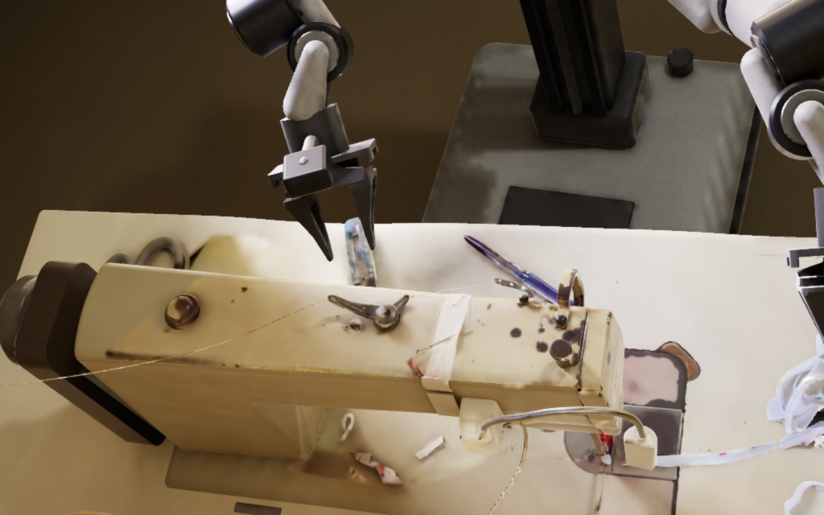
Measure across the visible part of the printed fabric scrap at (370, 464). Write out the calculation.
Actual size: about 5.6 cm
Opposite edges: (352, 452), (401, 485)
Apparent size = sqrt((401 - 352)^2 + (485 - 452)^2) = 59 px
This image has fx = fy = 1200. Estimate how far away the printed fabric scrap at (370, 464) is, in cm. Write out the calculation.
Distance from the camera = focal length * actual size / apparent size = 1200 * 5.6 / 59 = 113.9 cm
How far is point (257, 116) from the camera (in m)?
2.34
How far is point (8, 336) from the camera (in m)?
1.01
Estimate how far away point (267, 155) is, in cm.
228.8
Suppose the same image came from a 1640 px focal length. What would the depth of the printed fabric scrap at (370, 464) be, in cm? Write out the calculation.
Distance from the camera = focal length * actual size / apparent size = 1640 * 5.6 / 59 = 155.7 cm
